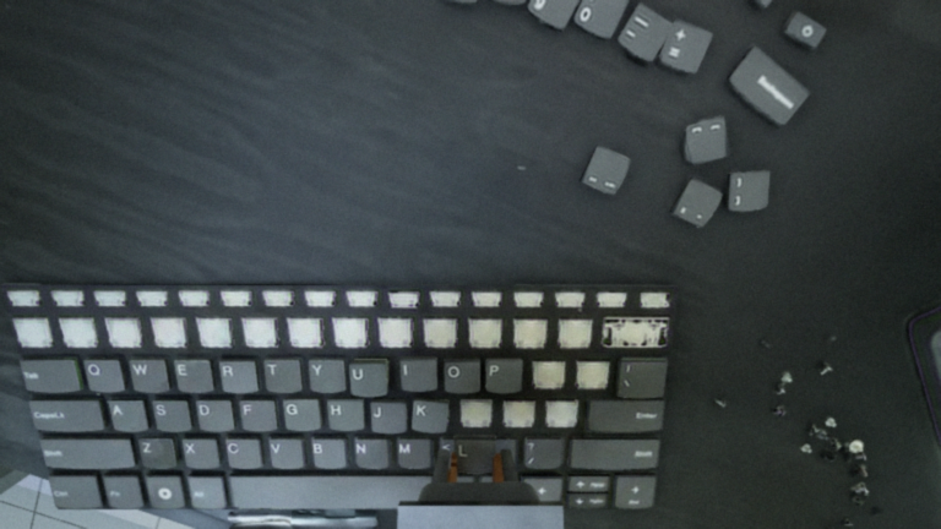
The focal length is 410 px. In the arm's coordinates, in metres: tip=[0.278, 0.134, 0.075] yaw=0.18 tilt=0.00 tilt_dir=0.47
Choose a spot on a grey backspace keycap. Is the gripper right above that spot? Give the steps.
Grey backspace keycap: pixel (778, 98)
Where the gripper would land: (473, 426)
Gap right in the image ≈ 0.113 m
Gap up in the image ≈ 0.137 m
Image right, in the arm's axes = (cos(yaw), sin(yaw)) = (cos(0.18), sin(0.18)) = (0.984, 0.179)
Image up, in the arm's axes = (-sin(yaw), cos(yaw)) = (-0.179, 0.984)
Move = gap right · image right + gap up · image up = 0.113 · (0.984, 0.179) + 0.137 · (-0.179, 0.984) = (0.087, 0.155) m
New position = tip + move = (0.278, 0.134) + (0.087, 0.155) = (0.365, 0.289) m
Length of the move = √(0.087² + 0.155²) = 0.178 m
Lined up (within 0.02 m)? 0.178 ≥ 0.02, so no
